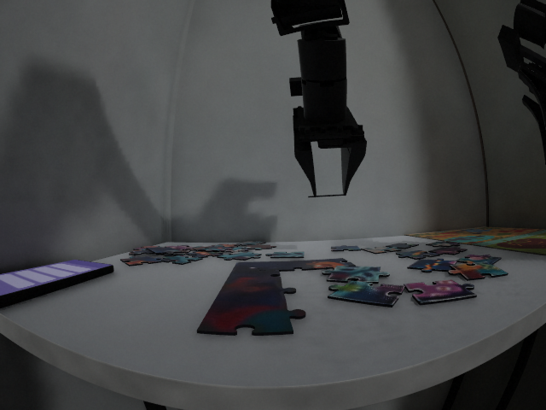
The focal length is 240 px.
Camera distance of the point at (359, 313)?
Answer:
12.7 cm
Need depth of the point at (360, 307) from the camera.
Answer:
13.6 cm
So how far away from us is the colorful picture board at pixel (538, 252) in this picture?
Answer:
15.7 cm
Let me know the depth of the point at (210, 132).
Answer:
52.7 cm
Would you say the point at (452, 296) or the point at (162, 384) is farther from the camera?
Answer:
the point at (452, 296)
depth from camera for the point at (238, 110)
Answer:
52.9 cm
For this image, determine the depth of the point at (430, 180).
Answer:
52.5 cm
